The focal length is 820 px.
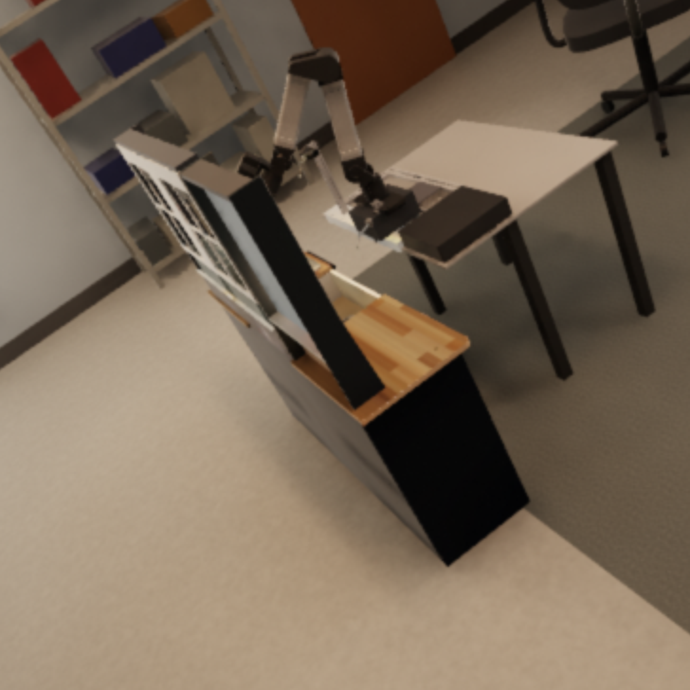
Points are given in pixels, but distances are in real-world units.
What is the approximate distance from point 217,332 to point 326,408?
1.725m

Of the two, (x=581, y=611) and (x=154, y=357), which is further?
(x=154, y=357)

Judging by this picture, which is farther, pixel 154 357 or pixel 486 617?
pixel 154 357

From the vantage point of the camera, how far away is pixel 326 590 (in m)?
2.074

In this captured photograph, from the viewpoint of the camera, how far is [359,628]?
6.307 feet

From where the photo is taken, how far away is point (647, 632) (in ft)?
5.201

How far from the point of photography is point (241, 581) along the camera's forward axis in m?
2.253

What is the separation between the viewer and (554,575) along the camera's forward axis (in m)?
1.797

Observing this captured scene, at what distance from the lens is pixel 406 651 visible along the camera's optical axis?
1806mm

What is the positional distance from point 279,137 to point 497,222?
593mm

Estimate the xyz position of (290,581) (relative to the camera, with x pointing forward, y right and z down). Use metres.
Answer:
(2.163, -0.147, 0.641)

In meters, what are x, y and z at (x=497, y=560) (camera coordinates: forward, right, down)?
(1.904, 0.364, 0.512)

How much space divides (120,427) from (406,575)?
175.5 centimetres

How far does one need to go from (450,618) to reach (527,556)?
23.5 centimetres

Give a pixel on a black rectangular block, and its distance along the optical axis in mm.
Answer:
(461, 230), 2022 mm

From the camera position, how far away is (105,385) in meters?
3.759

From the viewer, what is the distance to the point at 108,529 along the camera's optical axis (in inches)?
109.31

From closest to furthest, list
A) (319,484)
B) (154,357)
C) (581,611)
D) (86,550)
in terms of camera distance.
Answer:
(581,611), (319,484), (86,550), (154,357)
